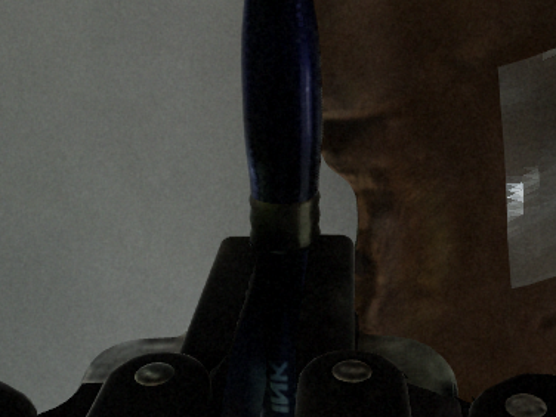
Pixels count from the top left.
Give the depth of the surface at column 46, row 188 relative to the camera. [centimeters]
25.2 centimeters
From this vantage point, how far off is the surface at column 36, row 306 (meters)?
0.267 meters
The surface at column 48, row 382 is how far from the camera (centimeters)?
27.6 centimeters
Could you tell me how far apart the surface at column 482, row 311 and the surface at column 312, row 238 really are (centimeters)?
9.0 centimeters
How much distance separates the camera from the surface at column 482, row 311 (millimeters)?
212 millimeters
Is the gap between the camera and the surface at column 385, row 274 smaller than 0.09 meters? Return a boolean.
false
